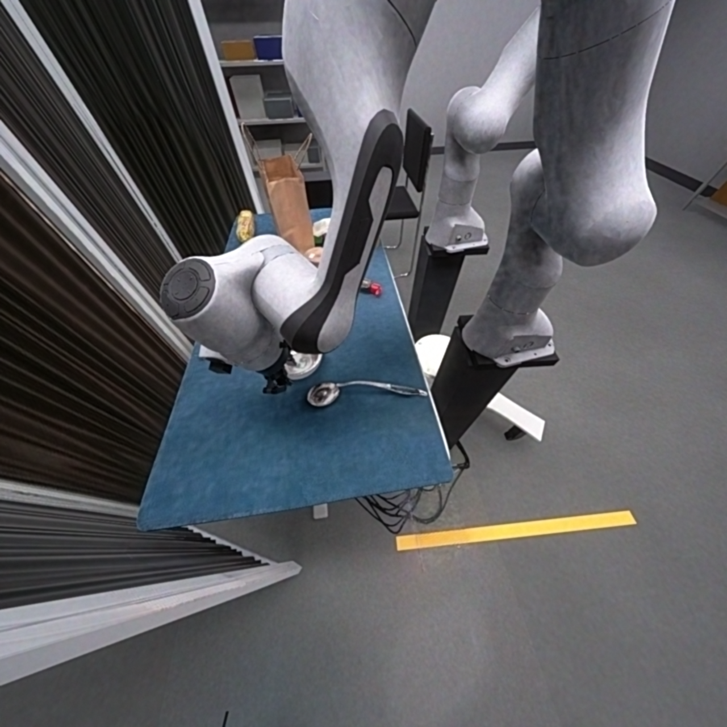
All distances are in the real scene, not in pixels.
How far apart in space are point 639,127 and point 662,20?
87 mm

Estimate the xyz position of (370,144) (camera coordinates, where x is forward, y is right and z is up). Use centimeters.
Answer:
(21.6, 0.5, 18.2)

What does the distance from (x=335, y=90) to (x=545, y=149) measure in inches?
11.79

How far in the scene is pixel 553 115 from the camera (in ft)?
1.01

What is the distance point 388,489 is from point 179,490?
404 mm

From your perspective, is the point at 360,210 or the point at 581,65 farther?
the point at 581,65

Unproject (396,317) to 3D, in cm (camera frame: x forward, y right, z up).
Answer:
(76.4, 9.6, 13.5)

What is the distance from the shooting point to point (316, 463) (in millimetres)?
525

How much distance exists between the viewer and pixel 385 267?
35.75 inches

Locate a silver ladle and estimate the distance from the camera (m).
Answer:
(327,391), 0.619 m

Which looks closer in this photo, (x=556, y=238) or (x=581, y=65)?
(x=581, y=65)

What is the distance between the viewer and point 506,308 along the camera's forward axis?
21.43 inches

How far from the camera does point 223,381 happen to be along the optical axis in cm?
64.2

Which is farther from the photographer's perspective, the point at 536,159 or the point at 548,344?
the point at 548,344

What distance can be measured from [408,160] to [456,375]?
5.245 feet

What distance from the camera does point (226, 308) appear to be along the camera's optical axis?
11.24 inches

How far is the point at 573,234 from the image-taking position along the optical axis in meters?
0.36

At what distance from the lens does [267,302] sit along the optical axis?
0.31 metres

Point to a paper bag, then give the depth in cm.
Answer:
(284, 204), 75.7 cm
